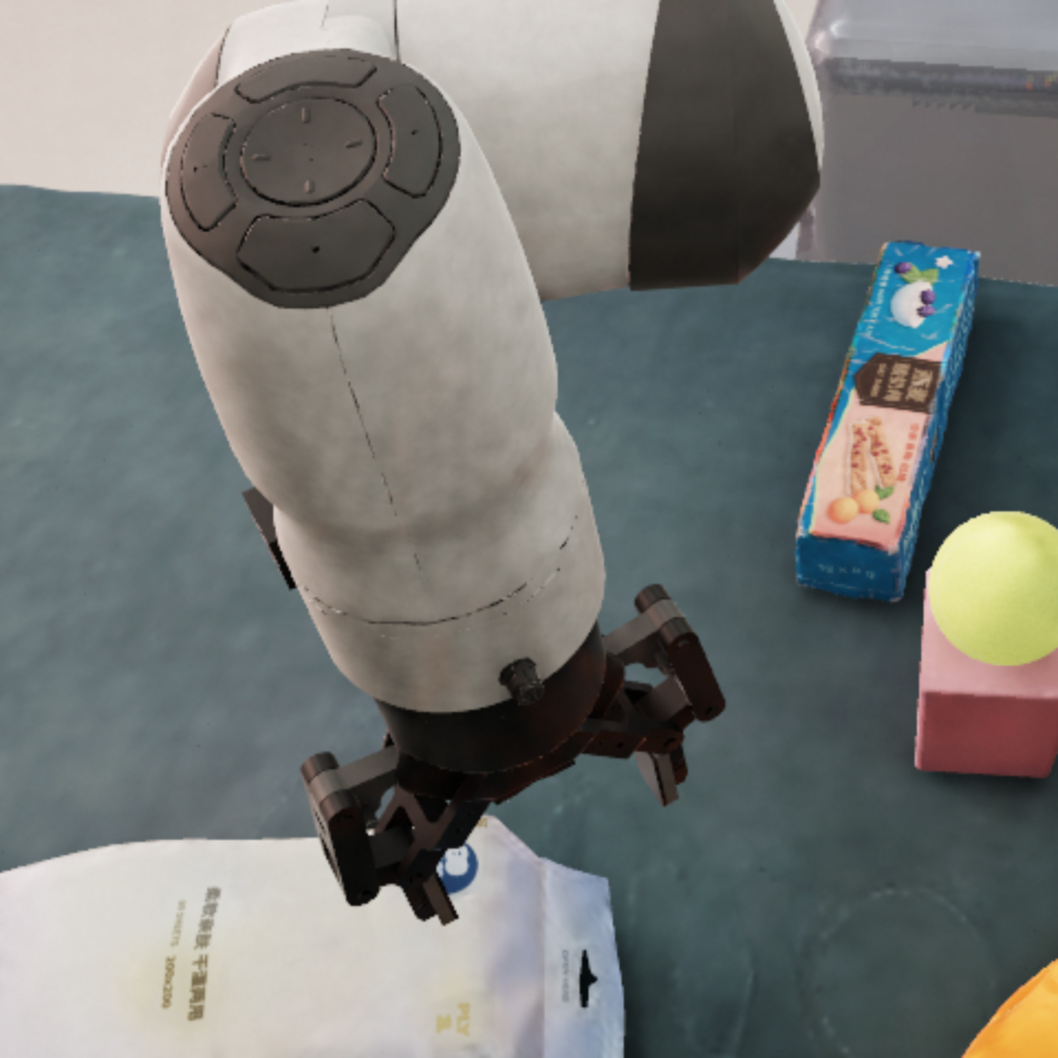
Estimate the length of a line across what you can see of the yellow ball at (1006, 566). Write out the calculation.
Real size ≈ 6.6 cm
Opposite edges: (1006, 511), (1006, 665)
Apparent size = 665 - 511 = 154 px
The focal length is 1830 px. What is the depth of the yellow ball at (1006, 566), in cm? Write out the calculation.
Depth = focal length * real size / apparent size = 1830 * 6.6 / 154 = 78.4 cm
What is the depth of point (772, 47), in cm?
50.1
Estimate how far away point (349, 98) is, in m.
0.428
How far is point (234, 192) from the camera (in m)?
0.417
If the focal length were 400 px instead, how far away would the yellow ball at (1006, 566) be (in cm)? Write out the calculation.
Depth = focal length * real size / apparent size = 400 * 6.6 / 154 = 17.1 cm
